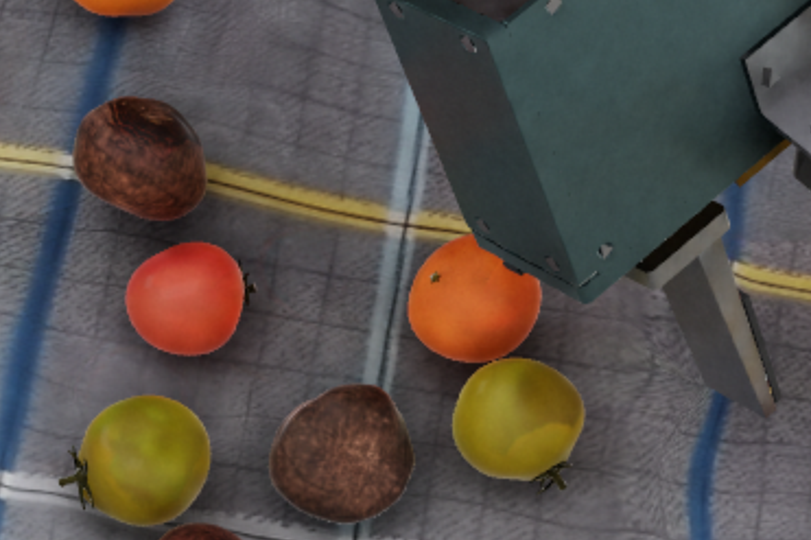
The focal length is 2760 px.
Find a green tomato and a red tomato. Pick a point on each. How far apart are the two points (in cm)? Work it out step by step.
Green tomato: pixel (160, 453), depth ≈ 77.4 cm
Red tomato: pixel (182, 287), depth ≈ 80.2 cm
Difference in the image plane ≈ 4.9 cm
Depth difference = 80.2 - 77.4 = 2.8 cm
Straight-line distance = √(difference in the image plane² + depth difference²) = √(4.9² + 2.8²) = 5.6 cm
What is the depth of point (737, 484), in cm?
81.4
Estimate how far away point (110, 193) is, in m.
0.811
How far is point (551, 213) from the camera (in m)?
0.643
